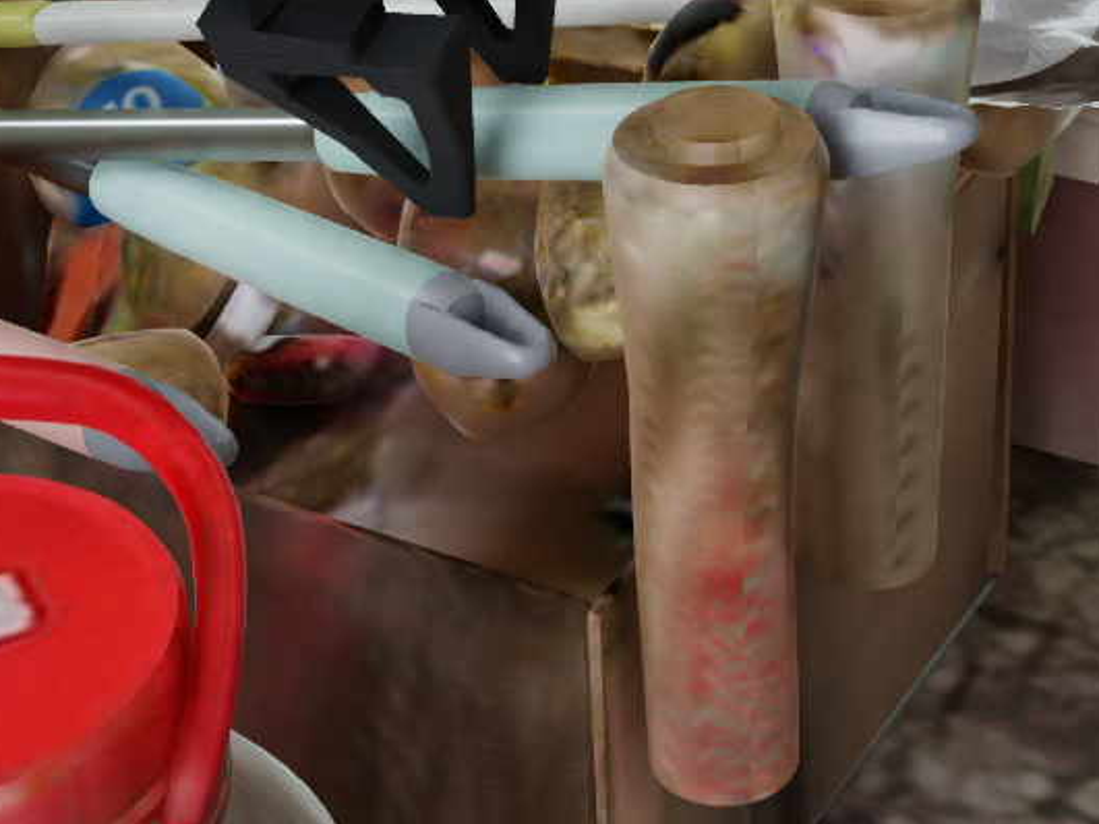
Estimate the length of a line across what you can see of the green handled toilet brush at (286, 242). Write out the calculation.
Physical span ≈ 2.6 cm
Opposite edges: (266, 293), (300, 209)
Span in pixels = √((300 − 266)² + (293 − 209)²) = 91 px
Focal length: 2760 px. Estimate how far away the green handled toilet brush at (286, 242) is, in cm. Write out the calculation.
Distance = focal length × physical span ÷ span in pixels = 2760 × 2.6 ÷ 91 = 78.9 cm
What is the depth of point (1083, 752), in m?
0.923
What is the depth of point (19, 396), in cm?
57.9
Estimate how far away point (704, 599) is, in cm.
69.8
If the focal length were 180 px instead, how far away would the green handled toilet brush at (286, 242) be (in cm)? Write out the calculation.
Distance = focal length × physical span ÷ span in pixels = 180 × 2.6 ÷ 91 = 5.1 cm
